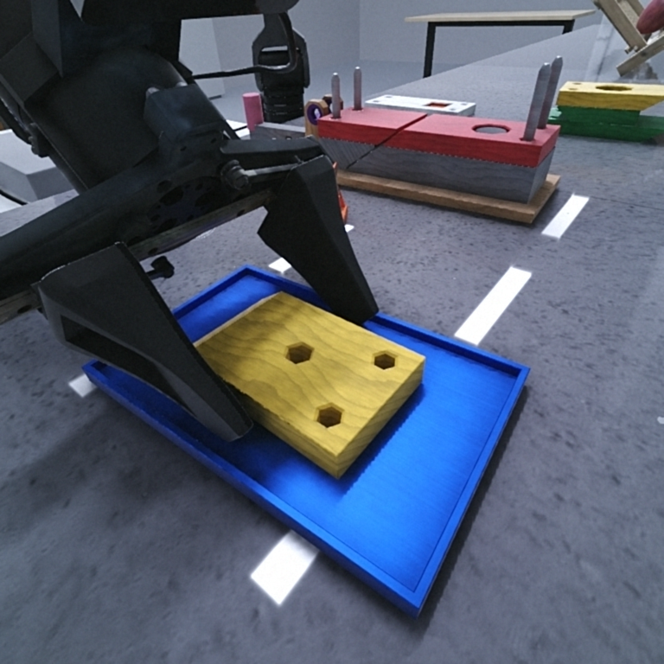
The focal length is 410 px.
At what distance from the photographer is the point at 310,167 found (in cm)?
17.4

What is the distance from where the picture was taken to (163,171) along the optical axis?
0.136m

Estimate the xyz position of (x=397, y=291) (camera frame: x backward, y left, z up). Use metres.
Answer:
(-0.227, -0.036, 0.022)

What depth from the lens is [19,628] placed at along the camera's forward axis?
0.110 metres

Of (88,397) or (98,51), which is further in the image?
(88,397)

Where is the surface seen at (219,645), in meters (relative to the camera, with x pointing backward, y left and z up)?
(-0.106, 0.029, -0.081)

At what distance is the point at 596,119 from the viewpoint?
42.2cm

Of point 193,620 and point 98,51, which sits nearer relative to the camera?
point 193,620

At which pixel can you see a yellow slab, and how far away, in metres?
(580, 95), 0.418 metres

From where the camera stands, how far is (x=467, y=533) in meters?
0.125

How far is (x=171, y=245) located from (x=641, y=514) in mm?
187

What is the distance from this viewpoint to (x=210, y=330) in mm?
199

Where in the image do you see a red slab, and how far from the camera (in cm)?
(433, 136), 29.7 cm

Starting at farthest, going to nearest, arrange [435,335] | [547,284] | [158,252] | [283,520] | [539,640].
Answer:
1. [547,284]
2. [435,335]
3. [158,252]
4. [283,520]
5. [539,640]

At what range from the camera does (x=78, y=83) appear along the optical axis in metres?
0.132

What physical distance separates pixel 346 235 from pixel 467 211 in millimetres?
162

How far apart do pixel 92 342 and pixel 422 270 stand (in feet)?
0.575

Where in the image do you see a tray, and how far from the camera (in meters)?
[459, 413], 0.154 meters

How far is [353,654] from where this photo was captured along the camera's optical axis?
10.3 cm

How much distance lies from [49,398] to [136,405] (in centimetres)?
4.9
